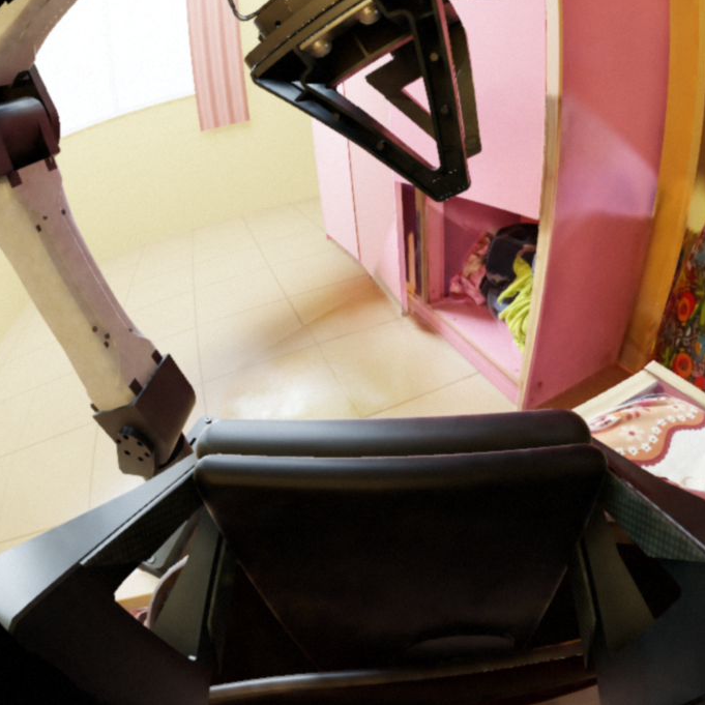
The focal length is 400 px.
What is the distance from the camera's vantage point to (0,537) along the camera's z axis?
29.38 inches

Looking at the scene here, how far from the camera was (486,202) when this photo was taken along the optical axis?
75.3cm

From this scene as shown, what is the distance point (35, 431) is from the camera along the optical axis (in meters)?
1.10

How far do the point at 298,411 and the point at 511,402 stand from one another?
56.1 centimetres

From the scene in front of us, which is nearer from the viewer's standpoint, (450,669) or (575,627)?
(450,669)

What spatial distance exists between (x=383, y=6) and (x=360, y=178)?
4.559 ft

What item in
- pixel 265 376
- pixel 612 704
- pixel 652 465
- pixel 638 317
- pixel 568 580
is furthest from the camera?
pixel 265 376

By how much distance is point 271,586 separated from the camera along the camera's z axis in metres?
0.10

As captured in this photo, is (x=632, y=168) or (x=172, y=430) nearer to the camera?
(x=172, y=430)

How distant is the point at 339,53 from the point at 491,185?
0.71m

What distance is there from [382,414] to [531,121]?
75.0 cm

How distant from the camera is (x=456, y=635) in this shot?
0.10 m

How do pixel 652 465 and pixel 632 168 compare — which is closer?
pixel 652 465

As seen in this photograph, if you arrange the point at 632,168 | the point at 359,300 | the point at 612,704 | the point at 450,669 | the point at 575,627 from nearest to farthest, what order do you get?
the point at 612,704 → the point at 450,669 → the point at 575,627 → the point at 632,168 → the point at 359,300

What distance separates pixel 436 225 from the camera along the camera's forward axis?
1134 mm

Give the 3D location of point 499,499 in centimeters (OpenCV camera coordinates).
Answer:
(2.8, 2.9, 7.1)

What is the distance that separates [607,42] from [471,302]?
903 millimetres

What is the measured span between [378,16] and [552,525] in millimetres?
145

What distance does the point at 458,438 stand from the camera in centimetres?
8.0

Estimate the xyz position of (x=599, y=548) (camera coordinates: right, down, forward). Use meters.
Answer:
(0.058, 0.048, 0.075)

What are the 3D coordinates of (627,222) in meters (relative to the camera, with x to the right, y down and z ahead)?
(0.624, -0.303, 0.728)

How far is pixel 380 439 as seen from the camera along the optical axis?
8.3cm

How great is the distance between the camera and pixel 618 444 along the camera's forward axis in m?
0.33
